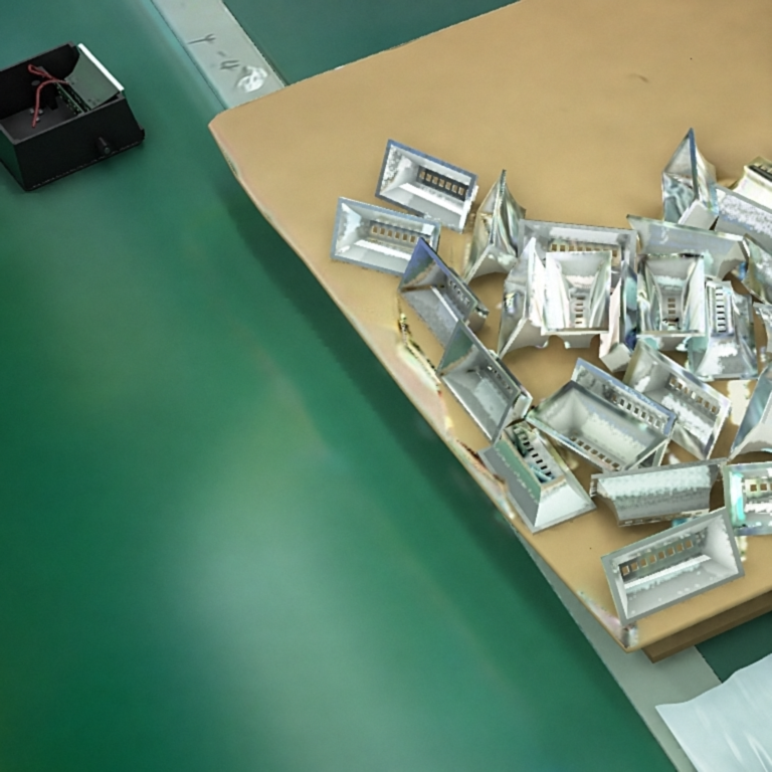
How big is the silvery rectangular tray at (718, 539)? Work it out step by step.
Actual span ≈ 6.3 cm
Edge pixels: (611, 591), (735, 541)
Span in pixels = √((735 − 611)² + (591 − 541)²) = 134 px
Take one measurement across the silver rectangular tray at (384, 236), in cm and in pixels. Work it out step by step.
Actual span ≈ 3.4 cm
Edge pixels: (376, 270), (391, 210)
Span in pixels = √((391 − 376)² + (270 − 210)²) = 62 px
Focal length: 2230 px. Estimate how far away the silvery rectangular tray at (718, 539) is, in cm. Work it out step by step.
Depth = focal length × actual span / span in pixels = 2230 × 6.3 / 134 = 104.8 cm
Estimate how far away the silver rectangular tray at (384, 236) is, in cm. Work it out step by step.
Depth = focal length × actual span / span in pixels = 2230 × 3.4 / 62 = 122.3 cm
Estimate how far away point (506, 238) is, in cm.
118.8
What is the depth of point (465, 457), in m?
1.09
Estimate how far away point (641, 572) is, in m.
1.02
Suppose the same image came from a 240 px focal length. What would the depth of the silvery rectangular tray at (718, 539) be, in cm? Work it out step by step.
Depth = focal length × actual span / span in pixels = 240 × 6.3 / 134 = 11.3 cm
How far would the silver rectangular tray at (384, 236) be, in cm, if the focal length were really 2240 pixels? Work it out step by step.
Depth = focal length × actual span / span in pixels = 2240 × 3.4 / 62 = 122.8 cm
